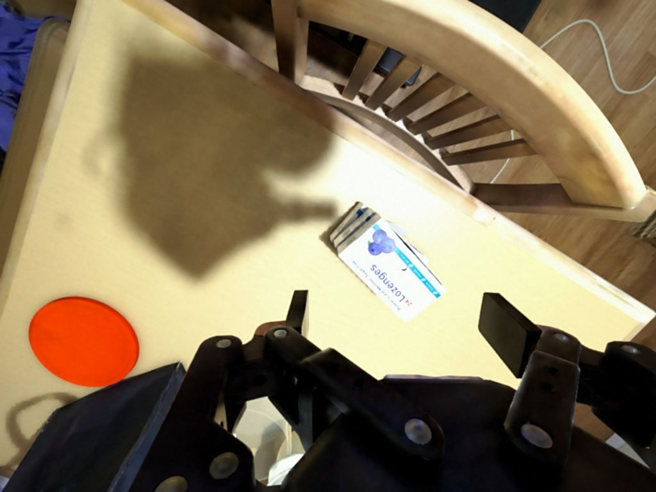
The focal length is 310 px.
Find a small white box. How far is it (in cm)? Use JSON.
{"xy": [377, 241], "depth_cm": 34.5}
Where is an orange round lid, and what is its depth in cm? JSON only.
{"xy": [65, 349], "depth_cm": 47.9}
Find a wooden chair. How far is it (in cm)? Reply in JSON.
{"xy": [491, 46], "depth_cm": 27.5}
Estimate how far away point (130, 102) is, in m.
0.380
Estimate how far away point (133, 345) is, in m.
0.477
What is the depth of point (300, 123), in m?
0.390
